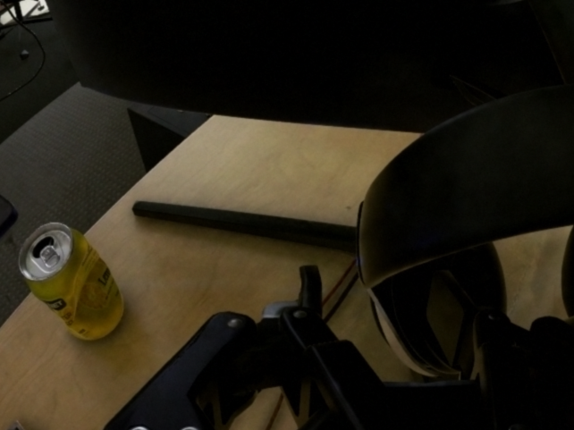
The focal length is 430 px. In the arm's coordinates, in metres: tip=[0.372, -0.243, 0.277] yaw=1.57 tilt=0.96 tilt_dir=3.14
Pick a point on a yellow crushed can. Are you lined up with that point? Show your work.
Yellow crushed can: pixel (51, 249)
Going straight down, the gripper lands at: (326, 410)
Error right in the image: about -0.226 m
Error up in the image: about 0.082 m
Image right, in the arm's axes = (cos(yaw), sin(yaw)) = (cos(1.57), sin(1.57)) = (0.001, 1.000)
Image up, in the arm's axes = (-sin(yaw), cos(yaw)) = (-1.000, 0.001)
Move = error right * image right + error up * image up = -0.226 * (0.001, 1.000) + 0.082 * (-1.000, 0.001) = (-0.082, -0.226) m
New position = tip + move = (0.372, -0.243) + (-0.082, -0.226) = (0.290, -0.469) m
Distance to move = sqrt((-0.082)^2 + (-0.226)^2) = 0.240 m
Lined up (within 0.02 m)? 0.240 >= 0.02, so no
